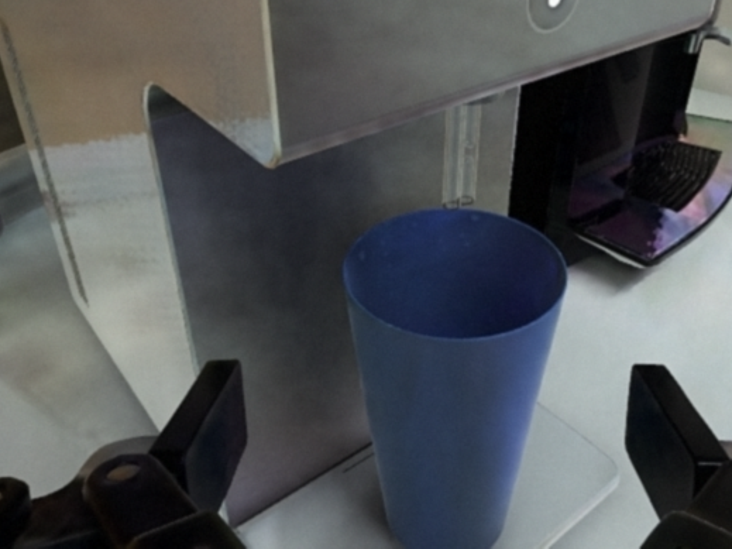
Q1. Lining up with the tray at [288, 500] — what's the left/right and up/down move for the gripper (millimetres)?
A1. left by 70 mm, down by 152 mm

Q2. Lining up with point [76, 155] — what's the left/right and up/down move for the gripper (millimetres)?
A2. left by 163 mm, up by 18 mm

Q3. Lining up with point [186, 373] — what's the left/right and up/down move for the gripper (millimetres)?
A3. left by 103 mm, down by 65 mm

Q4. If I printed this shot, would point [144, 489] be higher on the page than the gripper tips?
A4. no

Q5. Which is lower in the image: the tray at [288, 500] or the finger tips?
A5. the tray at [288, 500]

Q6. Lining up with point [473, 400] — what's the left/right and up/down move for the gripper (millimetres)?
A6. right by 15 mm, down by 54 mm

